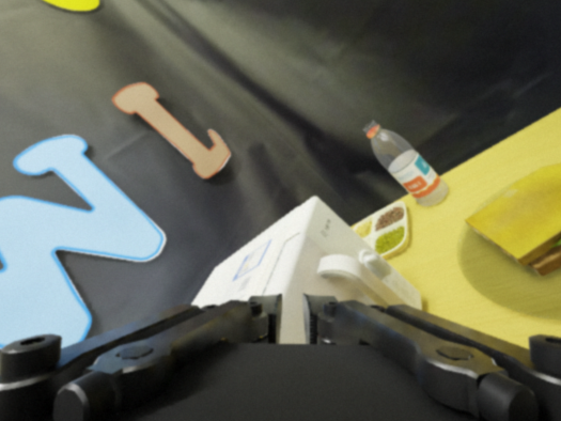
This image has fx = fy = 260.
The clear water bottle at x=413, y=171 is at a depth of 50.1 centimetres.
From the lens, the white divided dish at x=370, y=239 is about 60.5 centimetres away.
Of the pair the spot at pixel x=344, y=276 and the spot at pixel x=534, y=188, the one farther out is the spot at pixel x=534, y=188.
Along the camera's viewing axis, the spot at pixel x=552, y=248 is 28.7 centimetres out.
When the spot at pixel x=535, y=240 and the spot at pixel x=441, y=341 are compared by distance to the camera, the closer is the spot at pixel x=441, y=341.
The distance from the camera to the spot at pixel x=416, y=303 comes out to 36.6 centimetres.
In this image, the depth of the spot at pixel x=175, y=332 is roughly 5.2 centimetres.
